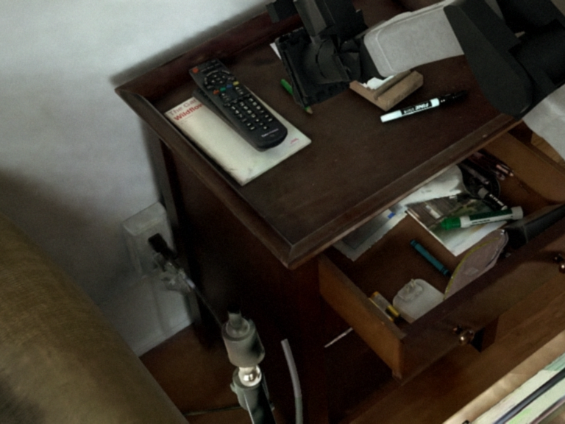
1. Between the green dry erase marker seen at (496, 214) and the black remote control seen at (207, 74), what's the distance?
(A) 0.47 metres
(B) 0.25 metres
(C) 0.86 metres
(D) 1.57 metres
A
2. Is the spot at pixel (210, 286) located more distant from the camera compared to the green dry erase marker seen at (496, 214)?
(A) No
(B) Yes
B
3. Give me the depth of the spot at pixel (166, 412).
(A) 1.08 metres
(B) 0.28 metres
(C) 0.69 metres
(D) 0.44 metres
A
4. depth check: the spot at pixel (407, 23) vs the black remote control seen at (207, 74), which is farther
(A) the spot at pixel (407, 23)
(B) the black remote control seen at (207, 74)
B
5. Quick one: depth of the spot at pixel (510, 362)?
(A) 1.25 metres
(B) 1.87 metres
B
